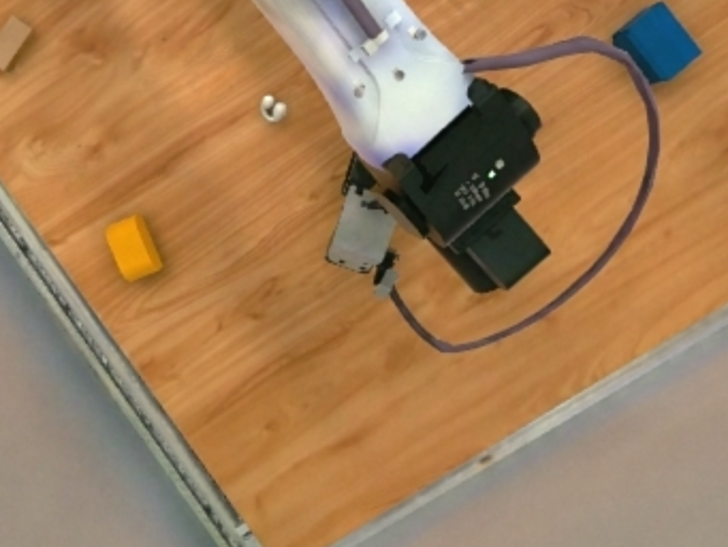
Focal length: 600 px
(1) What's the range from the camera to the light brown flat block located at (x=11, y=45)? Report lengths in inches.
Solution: Close to 21.2 inches.
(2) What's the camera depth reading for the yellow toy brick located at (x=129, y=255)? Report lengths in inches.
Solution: Maybe 22.1 inches.
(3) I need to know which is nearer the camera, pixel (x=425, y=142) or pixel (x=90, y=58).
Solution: Pixel (x=425, y=142) is closer to the camera.
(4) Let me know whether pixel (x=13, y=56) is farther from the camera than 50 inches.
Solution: No.
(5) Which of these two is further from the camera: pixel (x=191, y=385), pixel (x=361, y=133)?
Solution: Pixel (x=191, y=385), it's more distant.
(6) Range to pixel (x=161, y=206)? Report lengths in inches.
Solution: 23.6 inches, roughly.
